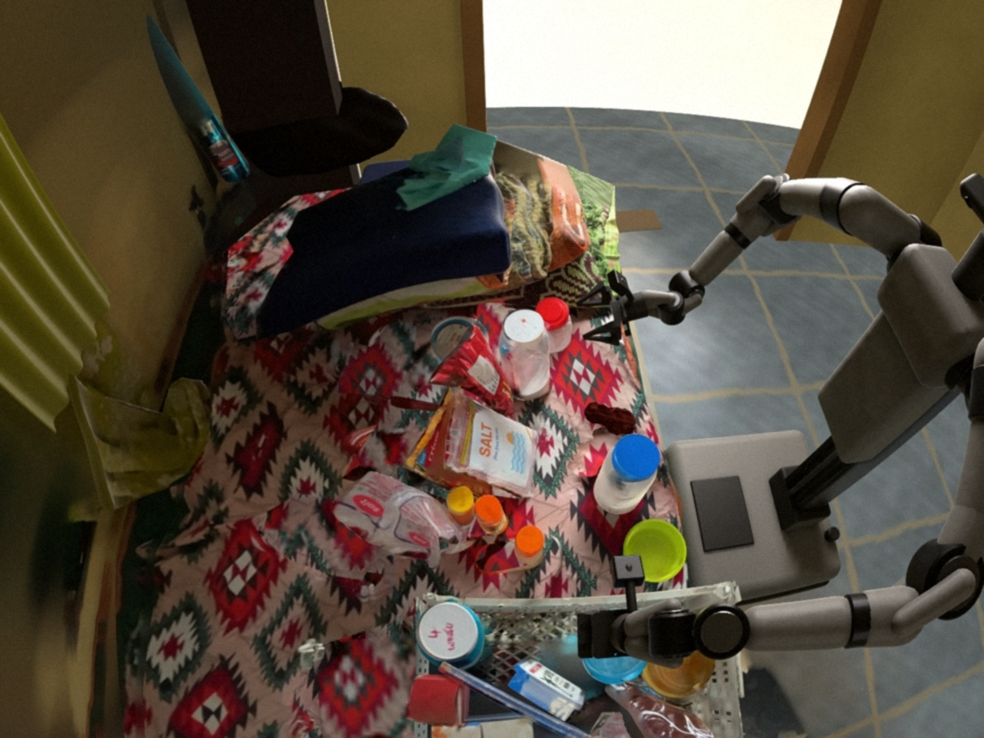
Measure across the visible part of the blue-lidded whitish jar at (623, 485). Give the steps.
True size: about 8.8 cm
Edge pixels: (599, 472), (643, 496)
Size in the image = sqrt((643 - 599)^2 + (496 - 472)^2) = 50 px
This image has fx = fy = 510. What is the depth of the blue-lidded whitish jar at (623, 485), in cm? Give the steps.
Depth = focal length * true size / size in the image = 510 * 8.8 / 50 = 89.8 cm
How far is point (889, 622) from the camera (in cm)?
38.2
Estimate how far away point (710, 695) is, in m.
0.69
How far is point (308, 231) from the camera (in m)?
1.12
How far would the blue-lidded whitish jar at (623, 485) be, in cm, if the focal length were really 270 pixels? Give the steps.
Depth = focal length * true size / size in the image = 270 * 8.8 / 50 = 47.5 cm
